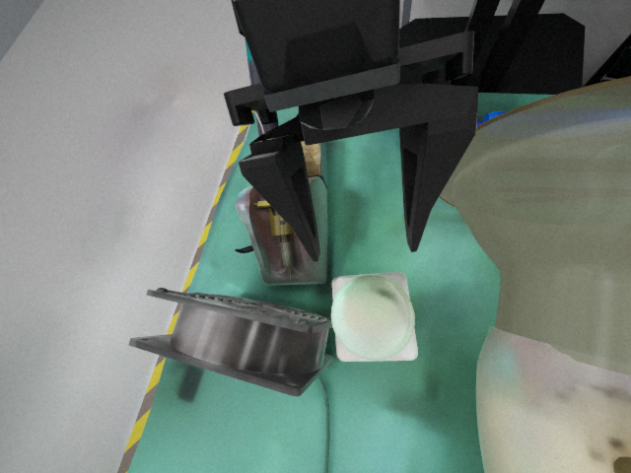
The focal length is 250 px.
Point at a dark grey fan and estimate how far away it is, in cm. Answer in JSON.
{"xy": [254, 343], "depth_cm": 15.9}
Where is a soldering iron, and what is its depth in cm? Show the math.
Position in the image: (285, 252)
Endpoints: (284, 234), (290, 279)
Size in pixels = √((290 − 284)² + (279 − 234)²) = 45 px
Real size ≈ 4.7 cm
Depth = focal length × real size / size in pixels = 250 × 4.7 / 45 = 26.1 cm
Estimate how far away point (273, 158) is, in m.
0.116
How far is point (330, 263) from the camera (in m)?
0.284
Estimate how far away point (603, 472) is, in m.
0.107
